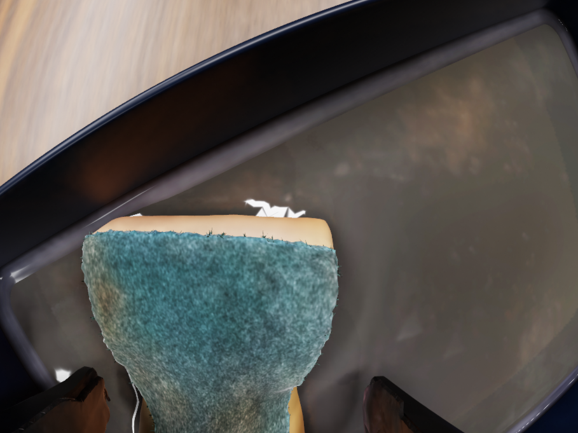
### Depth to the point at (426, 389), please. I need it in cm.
9.6

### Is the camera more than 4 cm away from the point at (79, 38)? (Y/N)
Y

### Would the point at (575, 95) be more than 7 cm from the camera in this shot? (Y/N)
Y

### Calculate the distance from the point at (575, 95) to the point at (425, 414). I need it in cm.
13.4

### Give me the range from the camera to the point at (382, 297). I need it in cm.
9.0

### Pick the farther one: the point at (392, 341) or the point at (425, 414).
point at (392, 341)

